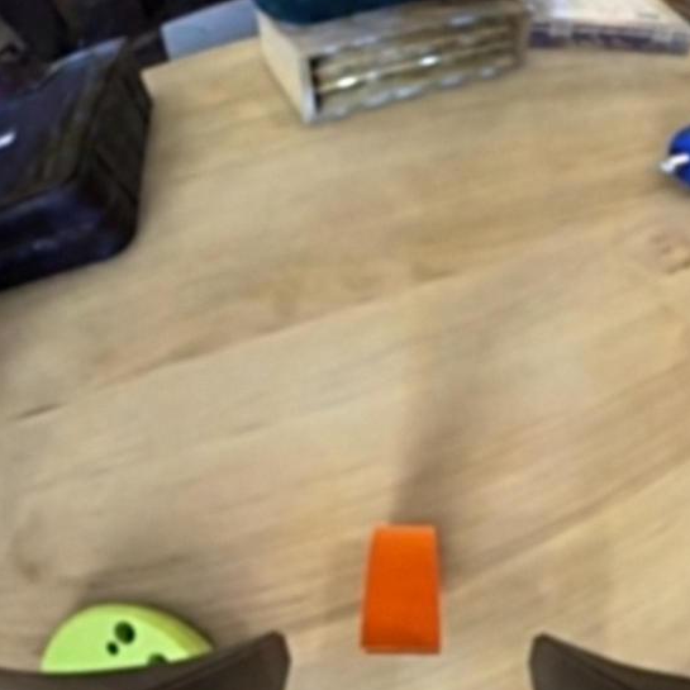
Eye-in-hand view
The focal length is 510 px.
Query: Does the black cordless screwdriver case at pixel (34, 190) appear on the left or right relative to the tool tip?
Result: It's left for the black cordless screwdriver case.
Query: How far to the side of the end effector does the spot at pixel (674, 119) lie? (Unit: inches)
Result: That's 8.0 inches right.
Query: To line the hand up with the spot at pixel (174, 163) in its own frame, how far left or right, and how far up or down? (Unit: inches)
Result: It's 6.5 inches left and 4.3 inches up.
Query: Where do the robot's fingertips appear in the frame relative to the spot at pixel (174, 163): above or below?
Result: The robot's fingertips appear below the spot at pixel (174, 163) in the frame.
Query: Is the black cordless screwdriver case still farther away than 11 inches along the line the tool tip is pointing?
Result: no
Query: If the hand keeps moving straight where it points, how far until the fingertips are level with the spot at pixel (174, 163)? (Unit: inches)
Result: I'd say 10.0 inches.
